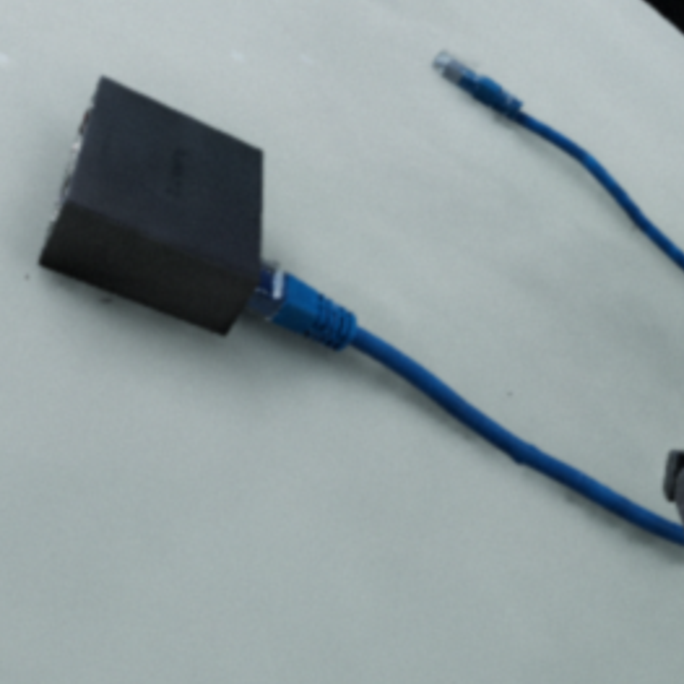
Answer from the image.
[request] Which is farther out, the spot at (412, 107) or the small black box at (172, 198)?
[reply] The spot at (412, 107)
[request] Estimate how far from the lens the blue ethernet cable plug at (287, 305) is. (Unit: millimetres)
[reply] 222 millimetres
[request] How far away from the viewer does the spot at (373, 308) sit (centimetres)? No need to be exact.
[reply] 26 centimetres
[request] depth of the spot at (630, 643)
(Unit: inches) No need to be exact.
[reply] 9 inches
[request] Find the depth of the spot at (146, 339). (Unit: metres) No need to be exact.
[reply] 0.20 metres
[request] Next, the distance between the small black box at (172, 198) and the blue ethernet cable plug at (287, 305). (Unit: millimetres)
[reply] 36 millimetres
